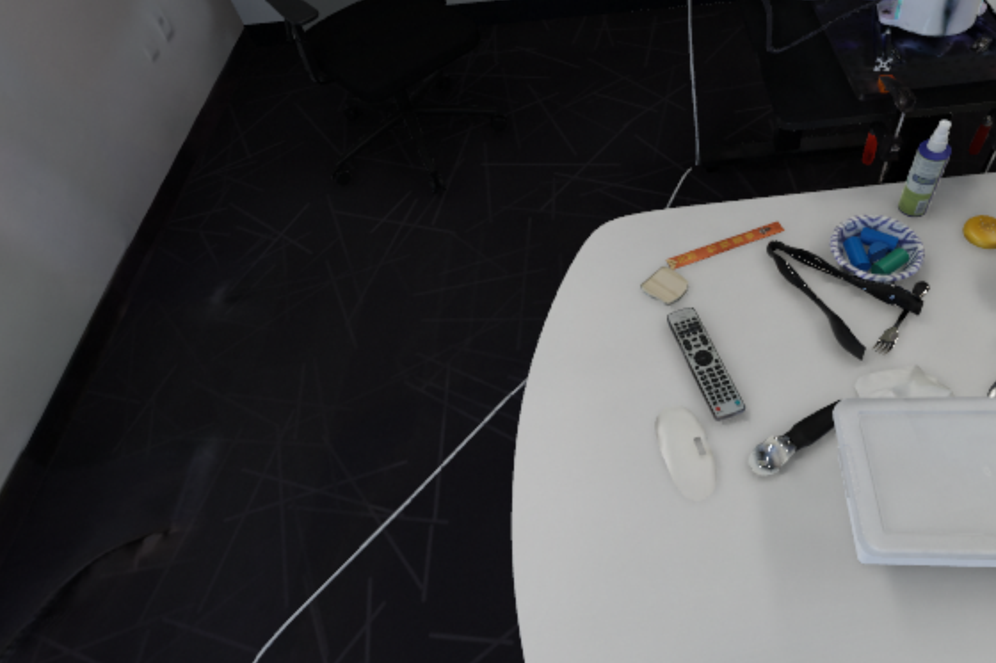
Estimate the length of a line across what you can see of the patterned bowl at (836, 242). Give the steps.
Physical size ≈ 15.2 cm
Edges: (830, 248), (924, 248)
Size in the image = 924 − 830 = 94 px
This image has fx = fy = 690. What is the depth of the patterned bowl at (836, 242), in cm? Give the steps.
Distance from the camera = focal length × physical size / size in the image = 690 × 15.2 / 94 = 111.6 cm
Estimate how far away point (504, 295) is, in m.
2.205
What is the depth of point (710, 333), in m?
1.137
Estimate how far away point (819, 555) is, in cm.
90.8
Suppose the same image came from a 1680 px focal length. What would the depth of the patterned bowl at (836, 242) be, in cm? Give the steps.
Distance from the camera = focal length × physical size / size in the image = 1680 × 15.2 / 94 = 271.7 cm
